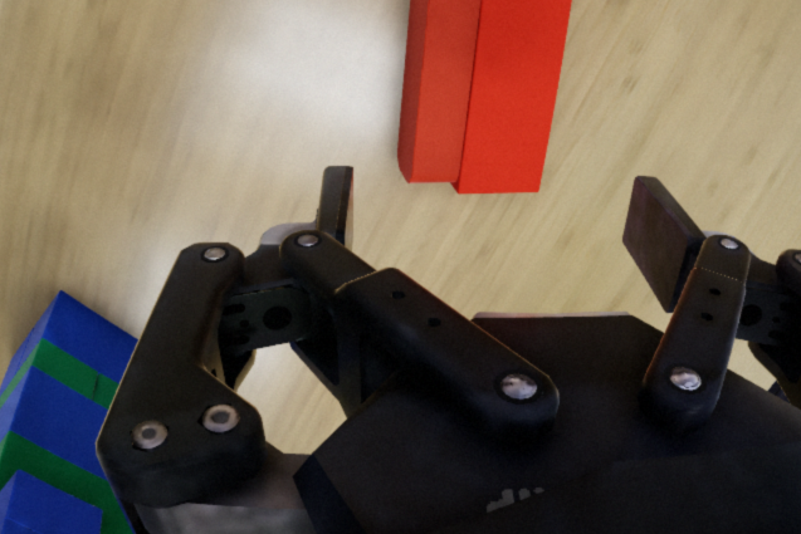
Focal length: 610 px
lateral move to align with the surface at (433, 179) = left: 1.3 centimetres
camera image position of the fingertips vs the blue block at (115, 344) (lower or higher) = higher
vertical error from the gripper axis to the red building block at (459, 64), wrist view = up: 2.0 centimetres
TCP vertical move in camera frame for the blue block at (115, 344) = down
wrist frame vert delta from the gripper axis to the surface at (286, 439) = down: 20.7 centimetres
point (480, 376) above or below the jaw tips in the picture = below
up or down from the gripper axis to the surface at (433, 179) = down
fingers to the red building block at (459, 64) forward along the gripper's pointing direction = 7.1 centimetres
